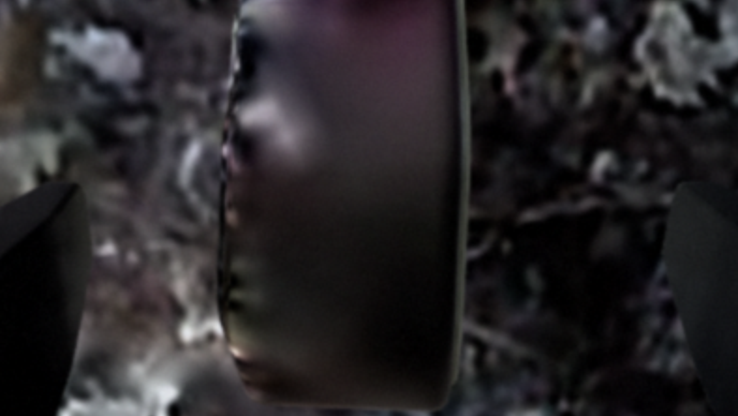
Measured from the camera, the tape measure at pixel (309, 143) is 11.7 centimeters away.
The distance between the camera and the point at (283, 244) comes out to 11.9 centimeters.
The distance between the lens and the point at (399, 193) is 11.8 centimeters.
